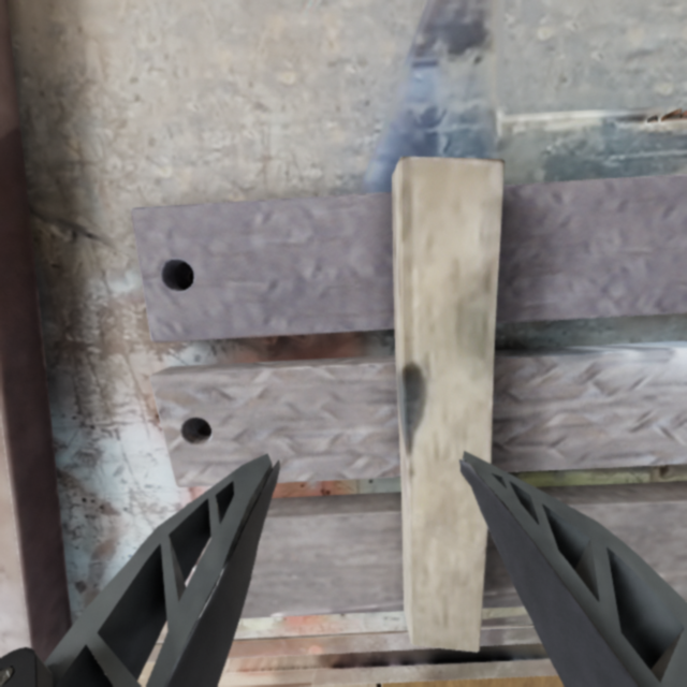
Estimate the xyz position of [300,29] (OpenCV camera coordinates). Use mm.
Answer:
(-23, -164, 157)

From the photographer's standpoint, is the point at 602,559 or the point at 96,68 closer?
the point at 602,559

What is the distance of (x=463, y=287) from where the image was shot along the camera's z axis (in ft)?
0.453

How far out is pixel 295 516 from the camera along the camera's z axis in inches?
7.18

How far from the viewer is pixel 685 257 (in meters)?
0.157

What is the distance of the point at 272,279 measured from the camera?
159mm

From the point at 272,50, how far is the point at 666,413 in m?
0.293

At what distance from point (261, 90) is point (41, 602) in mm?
335

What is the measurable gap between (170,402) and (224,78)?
0.177m

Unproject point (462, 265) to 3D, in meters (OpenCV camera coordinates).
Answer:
(0.054, -0.035, 0.137)

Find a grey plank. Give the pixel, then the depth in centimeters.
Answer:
(228, 407), 17.0 centimeters

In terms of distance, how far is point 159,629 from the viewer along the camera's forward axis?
0.072 m

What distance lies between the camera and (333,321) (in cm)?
16.2

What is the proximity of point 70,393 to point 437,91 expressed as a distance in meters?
0.278

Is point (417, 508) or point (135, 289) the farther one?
point (135, 289)

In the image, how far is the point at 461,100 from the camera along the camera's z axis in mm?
163

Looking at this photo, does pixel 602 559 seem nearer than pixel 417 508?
Yes

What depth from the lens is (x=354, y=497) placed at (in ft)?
0.643

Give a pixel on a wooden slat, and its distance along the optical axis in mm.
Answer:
(443,405), 147 mm
